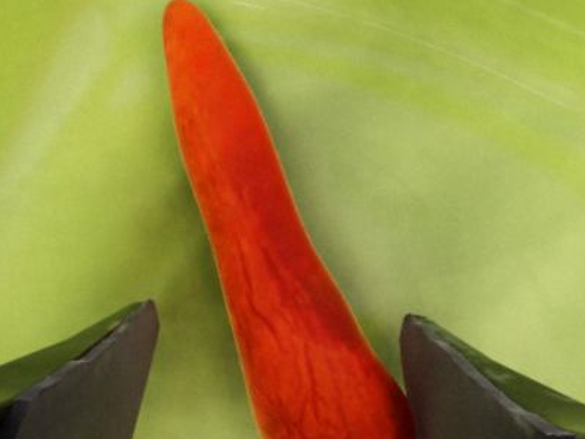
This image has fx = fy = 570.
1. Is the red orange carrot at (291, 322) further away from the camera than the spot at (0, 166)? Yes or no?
No
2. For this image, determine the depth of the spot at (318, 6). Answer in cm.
18.0 centimeters
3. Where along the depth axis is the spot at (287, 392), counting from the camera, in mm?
133 millimeters
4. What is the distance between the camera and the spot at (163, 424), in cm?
15.7 centimeters
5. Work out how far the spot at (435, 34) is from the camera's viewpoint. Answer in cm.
18.3 centimeters
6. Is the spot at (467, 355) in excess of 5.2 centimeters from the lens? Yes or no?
Yes
